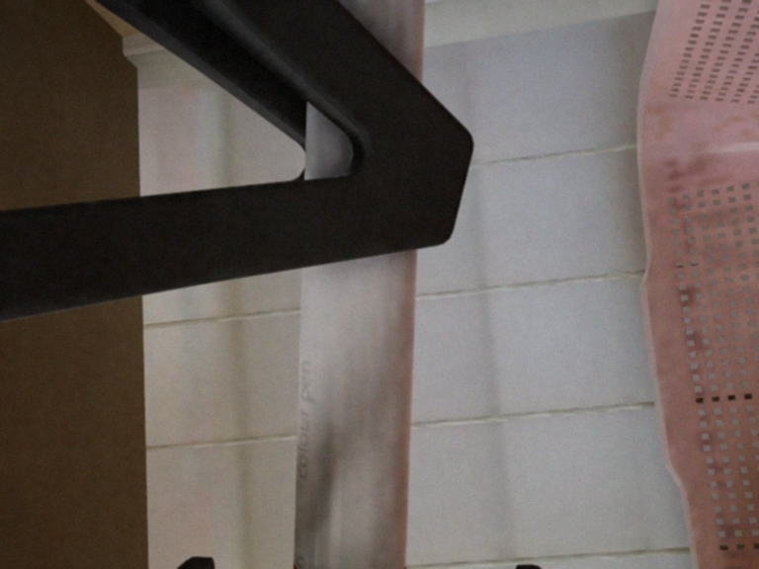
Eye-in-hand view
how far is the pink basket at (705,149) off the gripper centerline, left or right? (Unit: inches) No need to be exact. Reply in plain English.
The arm's lateral step to align the jaws with the pink basket at (705,149) is 6 inches to the right.
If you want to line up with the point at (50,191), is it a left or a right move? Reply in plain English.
Horizontally, the point at (50,191) is offset from the gripper to the left.
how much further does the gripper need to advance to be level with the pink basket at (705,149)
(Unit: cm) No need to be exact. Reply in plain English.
The axial distance from the jaws to the pink basket at (705,149) is 30 centimeters.
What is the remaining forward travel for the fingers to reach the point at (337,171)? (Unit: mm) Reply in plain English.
Counting only the direction the gripper points, the point at (337,171) is ahead of the jaw tips by 19 millimeters.
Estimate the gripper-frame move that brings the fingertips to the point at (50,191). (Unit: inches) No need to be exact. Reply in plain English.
Measured from the fingertips in the end effector's frame, the point at (50,191) lies 6 inches to the left, 1 inch down and 10 inches forward.
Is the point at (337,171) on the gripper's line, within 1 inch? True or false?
false
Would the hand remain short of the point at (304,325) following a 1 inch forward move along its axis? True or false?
false
